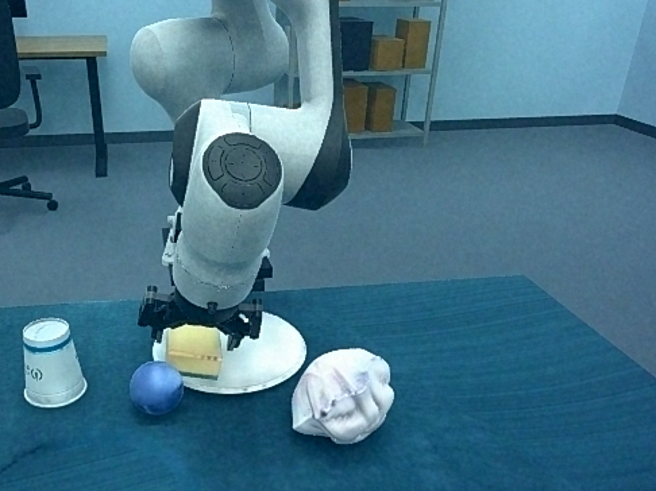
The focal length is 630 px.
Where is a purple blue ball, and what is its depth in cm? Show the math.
Location: (164, 393)
Edges: (129, 387), (183, 387)
Apparent span = 183 − 129 = 54 px
True span ≈ 6.1 cm
Distance from the camera = focal length × true span / apparent span = 630 × 6.1 / 54 = 71.2 cm
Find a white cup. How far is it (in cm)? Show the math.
Location: (54, 359)
Edges: (53, 318), (55, 407)
Apparent span = √((55 − 53)² + (407 − 318)²) = 89 px
True span ≈ 10.6 cm
Distance from the camera = focal length × true span / apparent span = 630 × 10.6 / 89 = 75.0 cm
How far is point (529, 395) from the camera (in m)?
0.78
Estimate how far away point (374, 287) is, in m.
1.03
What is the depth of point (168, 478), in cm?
65.4
